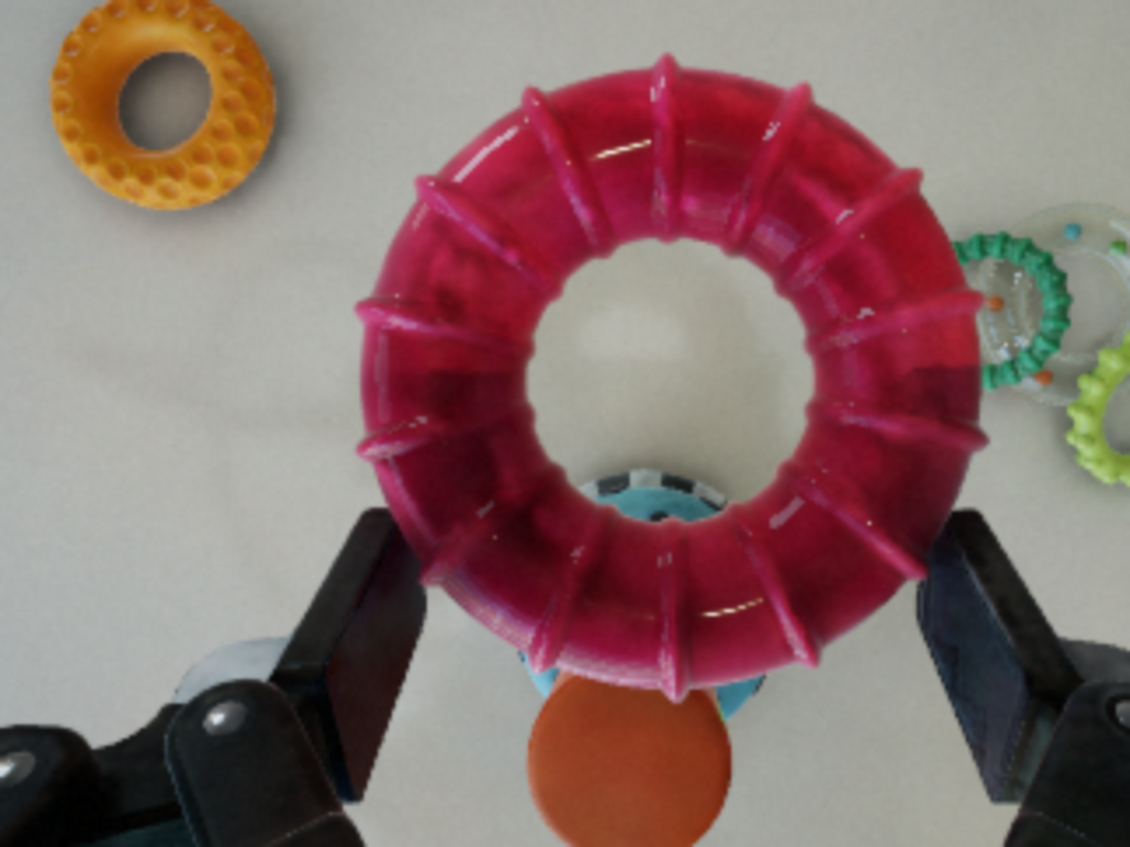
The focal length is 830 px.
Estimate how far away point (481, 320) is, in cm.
11.6
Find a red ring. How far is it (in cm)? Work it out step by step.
Position in the image: (690, 628)
Opposite edges: (671, 52), (671, 700)
Apparent size = 700 - 52 = 648 px
Actual size: about 9.0 cm
Depth = focal length * actual size / apparent size = 830 * 9.0 / 648 = 11.5 cm
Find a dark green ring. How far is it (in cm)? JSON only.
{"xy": [1054, 330], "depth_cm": 31.9}
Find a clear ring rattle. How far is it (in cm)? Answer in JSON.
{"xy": [1128, 246], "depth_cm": 33.3}
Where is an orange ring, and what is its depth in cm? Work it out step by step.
Position in the image: (162, 12)
Opposite edges: (82, 17), (242, 178)
Apparent size = sqrt((242 - 82)^2 + (178 - 17)^2) = 227 px
Actual size: about 8.7 cm
Depth = focal length * actual size / apparent size = 830 * 8.7 / 227 = 31.8 cm
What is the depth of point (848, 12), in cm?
35.5
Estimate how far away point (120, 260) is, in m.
0.356
